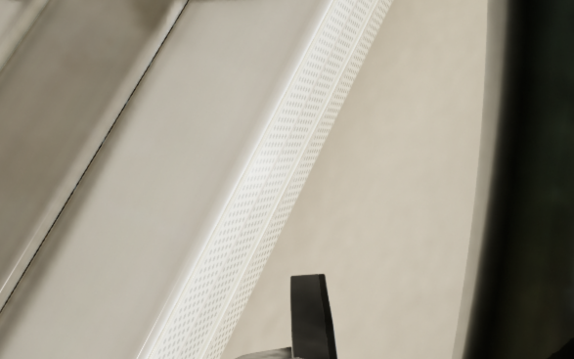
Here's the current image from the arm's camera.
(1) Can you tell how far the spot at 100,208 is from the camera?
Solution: 39 cm
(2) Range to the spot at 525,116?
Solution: 16 cm
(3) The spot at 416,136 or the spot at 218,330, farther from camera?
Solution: the spot at 416,136
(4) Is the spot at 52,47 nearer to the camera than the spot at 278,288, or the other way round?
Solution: the spot at 52,47
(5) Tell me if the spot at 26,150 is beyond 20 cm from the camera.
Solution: yes
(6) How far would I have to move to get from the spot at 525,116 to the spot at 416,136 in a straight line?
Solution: 38 cm
